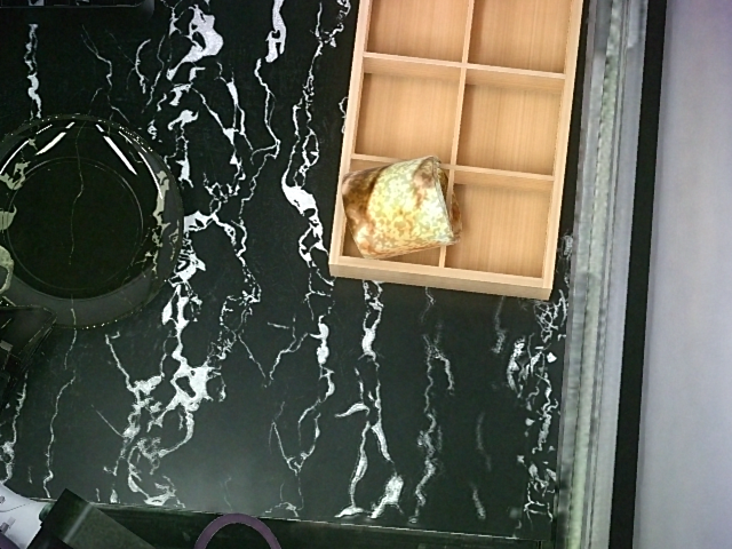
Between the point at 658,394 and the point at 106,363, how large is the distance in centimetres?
39.8

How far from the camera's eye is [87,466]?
6.862ft

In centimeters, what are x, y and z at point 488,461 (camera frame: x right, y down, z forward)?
(8.8, 13.4, 208.9)

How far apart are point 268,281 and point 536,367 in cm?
20.5

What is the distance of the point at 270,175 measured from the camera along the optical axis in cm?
212.4

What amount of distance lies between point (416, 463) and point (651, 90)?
0.912 metres

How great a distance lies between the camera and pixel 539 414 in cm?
209.4

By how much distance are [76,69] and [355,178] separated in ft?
0.791

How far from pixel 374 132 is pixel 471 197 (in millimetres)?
86

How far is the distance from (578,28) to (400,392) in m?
0.292

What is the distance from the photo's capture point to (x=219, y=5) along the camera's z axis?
7.035ft

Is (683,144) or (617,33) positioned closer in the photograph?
(683,144)

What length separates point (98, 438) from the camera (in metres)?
2.095

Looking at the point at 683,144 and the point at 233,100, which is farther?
the point at 233,100

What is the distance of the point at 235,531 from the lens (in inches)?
82.41

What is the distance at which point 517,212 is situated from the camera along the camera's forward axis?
2.111 m

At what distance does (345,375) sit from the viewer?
2100 mm

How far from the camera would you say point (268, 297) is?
2109mm

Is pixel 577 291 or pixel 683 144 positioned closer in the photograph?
pixel 683 144

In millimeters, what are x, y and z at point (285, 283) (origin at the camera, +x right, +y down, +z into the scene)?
(-59, 6, 2111)

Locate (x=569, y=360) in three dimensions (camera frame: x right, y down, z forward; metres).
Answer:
(0.149, 0.063, 2.125)
